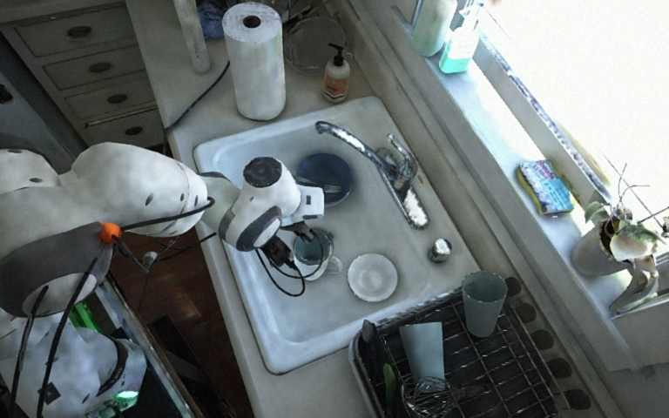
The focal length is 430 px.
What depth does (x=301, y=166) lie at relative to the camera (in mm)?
1313

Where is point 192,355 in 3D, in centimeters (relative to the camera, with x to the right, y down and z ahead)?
(-56.0, 57.7, 170.5)

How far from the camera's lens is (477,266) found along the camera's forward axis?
3.503 ft

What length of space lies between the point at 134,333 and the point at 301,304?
417 mm

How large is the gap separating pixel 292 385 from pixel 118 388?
357 mm

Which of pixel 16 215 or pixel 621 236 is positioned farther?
pixel 621 236

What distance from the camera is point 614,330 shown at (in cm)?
75.9

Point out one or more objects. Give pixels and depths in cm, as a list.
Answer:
- sponge pack (553,193): 84.8 cm
- drawer (111,28): 151.0 cm
- orchid (622,248): 61.3 cm
- white paper towel roll (255,52): 98.6 cm
- soap bottle (468,35): 90.9 cm

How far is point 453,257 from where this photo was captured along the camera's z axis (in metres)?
1.071

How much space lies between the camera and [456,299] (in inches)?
39.25

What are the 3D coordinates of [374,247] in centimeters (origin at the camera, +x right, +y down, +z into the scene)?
(11.6, 11.3, 126.6)

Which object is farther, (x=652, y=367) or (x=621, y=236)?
(x=652, y=367)

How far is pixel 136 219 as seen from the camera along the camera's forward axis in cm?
51.5

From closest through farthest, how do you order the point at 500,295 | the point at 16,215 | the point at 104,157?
the point at 16,215, the point at 104,157, the point at 500,295

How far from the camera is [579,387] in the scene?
2.885 feet

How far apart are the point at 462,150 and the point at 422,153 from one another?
13.5cm

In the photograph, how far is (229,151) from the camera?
1.168 m

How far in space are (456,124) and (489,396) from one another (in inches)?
23.87
